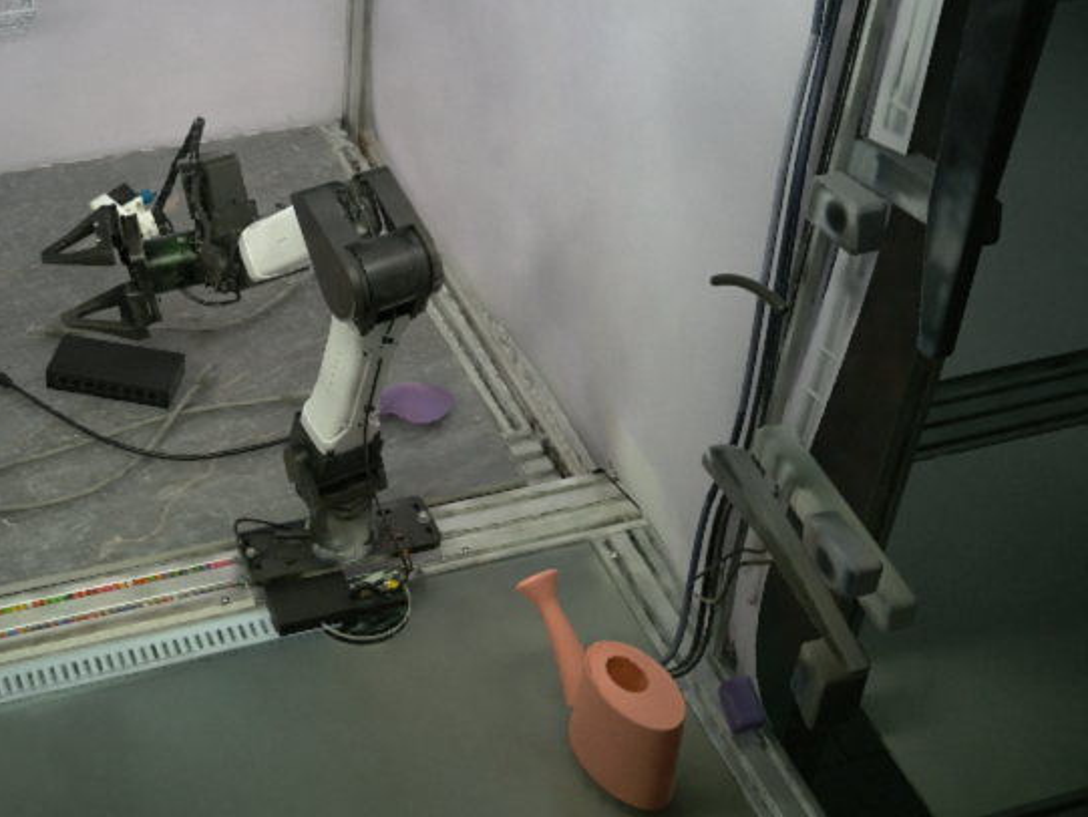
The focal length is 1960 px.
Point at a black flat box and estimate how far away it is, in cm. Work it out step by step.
Pixel: (113, 373)
Endpoints: (50, 360), (180, 382)
Apparent span = sqrt((180 - 50)^2 + (382 - 360)^2) = 132 px
Physical span: about 14.6 cm
Distance = focal length * physical span / apparent span = 1960 * 14.6 / 132 = 216.8 cm
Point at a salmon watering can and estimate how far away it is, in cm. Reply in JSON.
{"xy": [646, 709], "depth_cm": 169.7}
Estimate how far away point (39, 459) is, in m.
2.073
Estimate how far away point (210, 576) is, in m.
1.961
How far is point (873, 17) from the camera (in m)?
1.410
